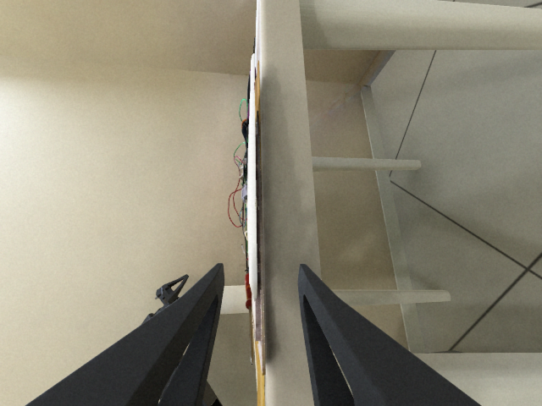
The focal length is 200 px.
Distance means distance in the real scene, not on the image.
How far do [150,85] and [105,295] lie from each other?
3.321 ft

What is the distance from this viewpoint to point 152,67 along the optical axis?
1056 mm

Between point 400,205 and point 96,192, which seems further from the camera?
point 400,205

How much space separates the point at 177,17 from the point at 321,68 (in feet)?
2.35

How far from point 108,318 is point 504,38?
1275 mm

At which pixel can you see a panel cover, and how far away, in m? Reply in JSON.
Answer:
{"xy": [252, 212], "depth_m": 0.115}

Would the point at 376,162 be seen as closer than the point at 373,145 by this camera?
Yes

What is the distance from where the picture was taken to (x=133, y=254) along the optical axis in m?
0.80

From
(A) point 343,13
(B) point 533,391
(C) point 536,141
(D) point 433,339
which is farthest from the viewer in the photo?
(D) point 433,339

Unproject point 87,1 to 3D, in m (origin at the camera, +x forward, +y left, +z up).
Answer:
(0.777, 0.725, 0.799)

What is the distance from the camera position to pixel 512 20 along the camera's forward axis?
29.8cm

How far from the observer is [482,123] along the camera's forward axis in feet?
2.03

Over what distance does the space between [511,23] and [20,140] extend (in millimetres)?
1593

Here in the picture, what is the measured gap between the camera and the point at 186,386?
0.234 ft

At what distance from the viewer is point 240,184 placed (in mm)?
933

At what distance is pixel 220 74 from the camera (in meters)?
1.09

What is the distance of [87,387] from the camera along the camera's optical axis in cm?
3.7

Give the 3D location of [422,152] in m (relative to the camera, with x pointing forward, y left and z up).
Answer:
(0.833, -0.641, 0.214)
